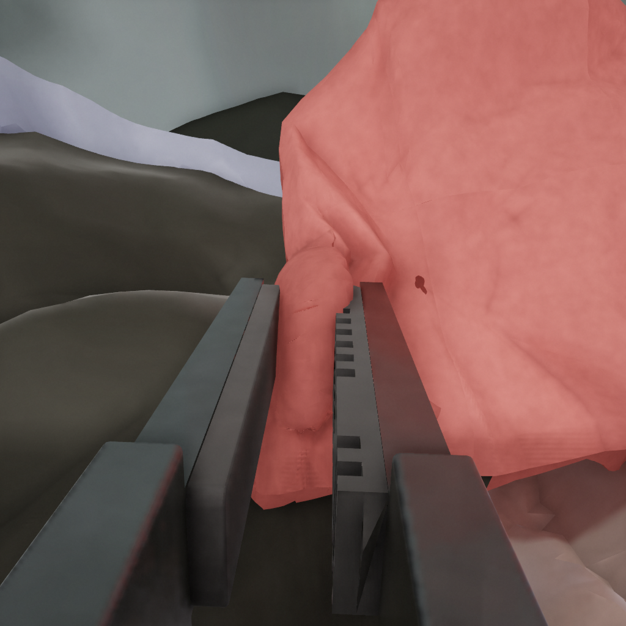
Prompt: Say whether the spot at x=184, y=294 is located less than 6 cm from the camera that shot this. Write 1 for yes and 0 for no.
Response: 0

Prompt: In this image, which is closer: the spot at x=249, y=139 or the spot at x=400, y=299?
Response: Of the spot at x=249, y=139 and the spot at x=400, y=299, the camera is closer to the spot at x=400, y=299.

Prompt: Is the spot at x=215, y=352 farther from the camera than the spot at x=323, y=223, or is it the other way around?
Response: Looking at the spot at x=215, y=352 and the spot at x=323, y=223, the one further back is the spot at x=323, y=223.

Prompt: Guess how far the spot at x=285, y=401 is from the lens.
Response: The camera sees the spot at x=285, y=401 at a depth of 8.8 cm.

